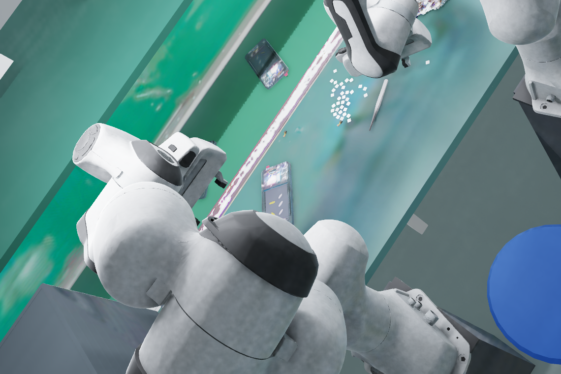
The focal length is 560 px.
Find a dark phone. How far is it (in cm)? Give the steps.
Position in the image: (264, 55)
Endpoints: (254, 72), (278, 54)
Size in the image = √((278 - 254)² + (72 - 54)²) = 30 px
True size ≈ 8.8 cm
Distance from the camera = focal length × true size / size in the image = 560 × 8.8 / 30 = 164.3 cm
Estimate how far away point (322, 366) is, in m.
0.547
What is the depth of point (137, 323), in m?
1.307
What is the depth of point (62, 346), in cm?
109.0
